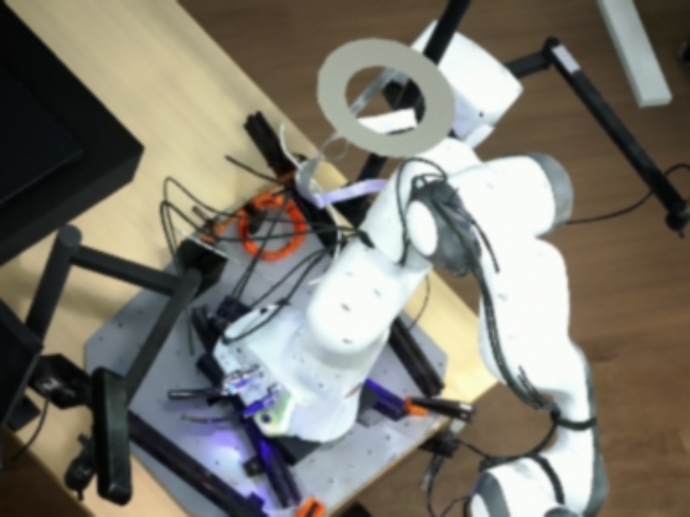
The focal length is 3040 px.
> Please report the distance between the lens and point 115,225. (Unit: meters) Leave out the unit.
4.44
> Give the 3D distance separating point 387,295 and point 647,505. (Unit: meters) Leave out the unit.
1.46
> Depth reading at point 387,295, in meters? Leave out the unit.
3.97
